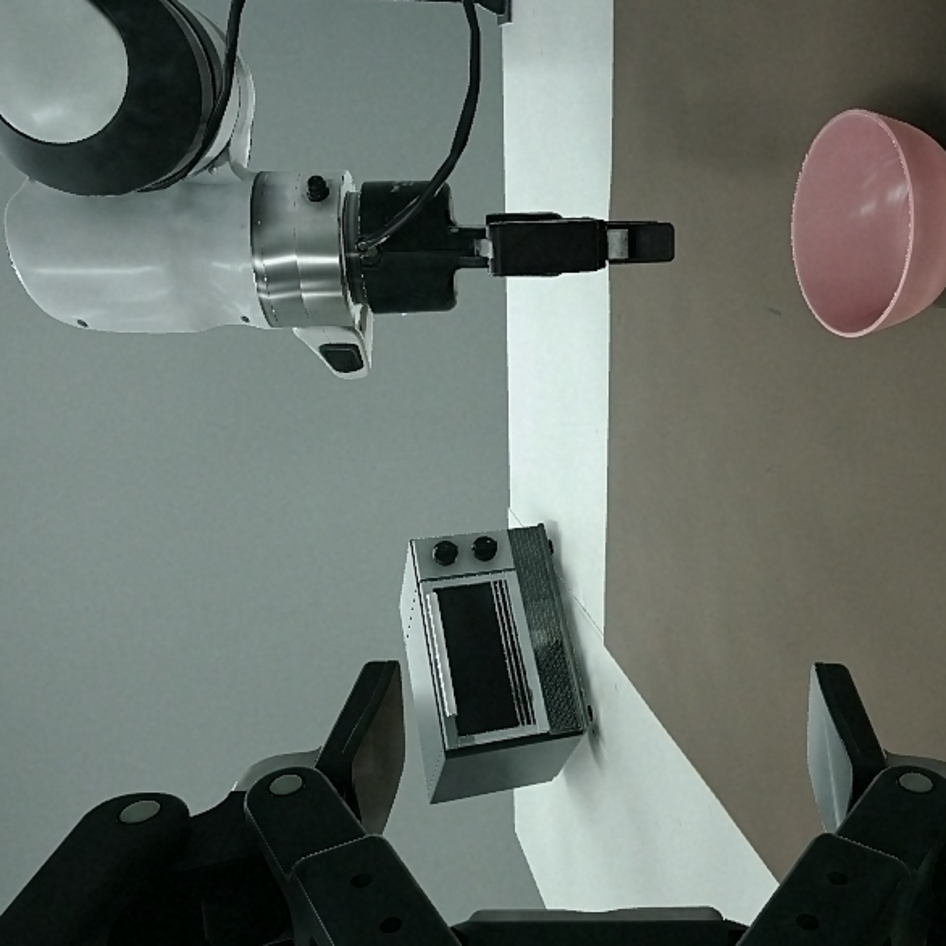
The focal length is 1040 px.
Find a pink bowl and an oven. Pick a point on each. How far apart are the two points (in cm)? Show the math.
Pink bowl: pixel (880, 215), depth ≈ 60.4 cm
Oven: pixel (473, 604), depth ≈ 132.5 cm
Gap in the image plane ≈ 47.9 cm
Depth gap = 132.5 − 60.4 = 72.1 cm
Straight-line distance = √(gap in the image plane² + depth gap²) = √(47.9² + 72.1²) = 86.6 cm
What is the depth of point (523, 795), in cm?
172.1
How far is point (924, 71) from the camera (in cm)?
57.2
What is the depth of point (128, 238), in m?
0.54
